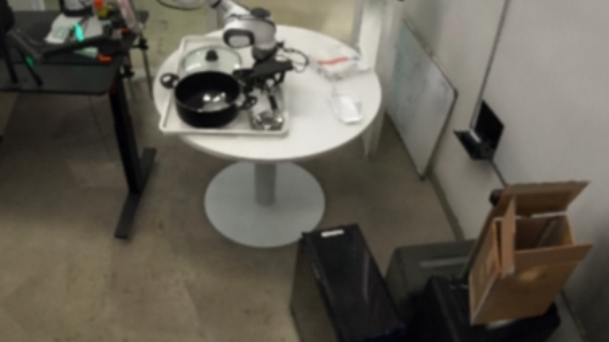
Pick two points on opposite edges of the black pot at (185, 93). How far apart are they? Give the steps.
True size ≈ 28.3 cm
Opposite edges: (174, 102), (255, 96)
Apparent size = √((255 − 174)² + (102 − 96)²) = 81 px
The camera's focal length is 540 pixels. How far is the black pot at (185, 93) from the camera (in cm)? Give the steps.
Depth = focal length × true size / apparent size = 540 × 28.3 / 81 = 188.7 cm
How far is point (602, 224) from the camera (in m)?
1.39
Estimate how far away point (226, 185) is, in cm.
267.5
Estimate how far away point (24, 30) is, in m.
2.12
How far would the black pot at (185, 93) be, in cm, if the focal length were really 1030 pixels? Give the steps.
Depth = focal length × true size / apparent size = 1030 × 28.3 / 81 = 359.9 cm
